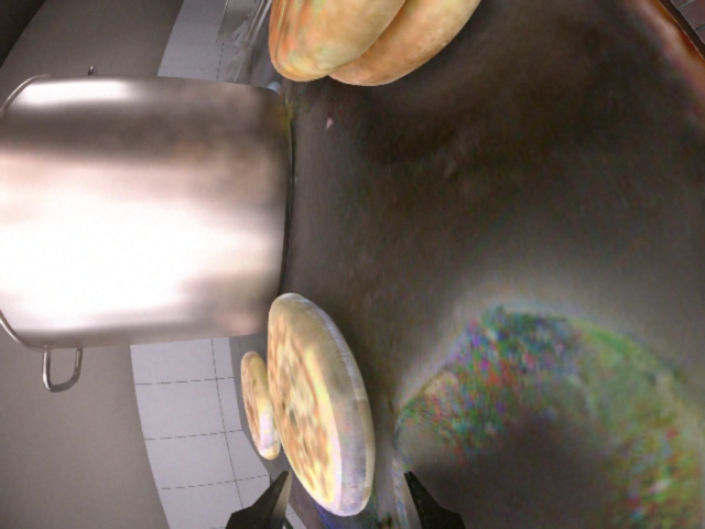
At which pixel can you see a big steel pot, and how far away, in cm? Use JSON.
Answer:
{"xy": [80, 170], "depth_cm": 14.9}

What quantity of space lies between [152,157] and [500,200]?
206mm

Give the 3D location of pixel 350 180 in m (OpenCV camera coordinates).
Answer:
(-0.001, -0.040, 0.147)

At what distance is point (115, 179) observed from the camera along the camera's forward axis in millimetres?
162

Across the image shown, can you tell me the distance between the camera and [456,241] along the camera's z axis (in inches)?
3.56

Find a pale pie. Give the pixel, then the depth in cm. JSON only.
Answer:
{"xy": [329, 445], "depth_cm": 11.8}

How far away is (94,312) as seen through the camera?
0.594ft

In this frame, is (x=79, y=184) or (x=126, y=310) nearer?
(x=79, y=184)

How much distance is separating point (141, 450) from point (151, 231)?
170.2 centimetres

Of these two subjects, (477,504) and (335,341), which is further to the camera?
(335,341)

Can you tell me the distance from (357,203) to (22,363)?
1.996 meters

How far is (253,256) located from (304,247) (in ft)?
0.150

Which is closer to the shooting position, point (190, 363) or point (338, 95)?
point (338, 95)

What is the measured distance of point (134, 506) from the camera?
1.066 metres

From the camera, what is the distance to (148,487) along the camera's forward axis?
114.3cm

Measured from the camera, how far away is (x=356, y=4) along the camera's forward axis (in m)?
0.062

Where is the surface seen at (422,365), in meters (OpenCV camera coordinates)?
(0.024, 0.035, 0.104)

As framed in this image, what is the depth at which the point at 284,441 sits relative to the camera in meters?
0.182

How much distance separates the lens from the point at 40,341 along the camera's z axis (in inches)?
6.89
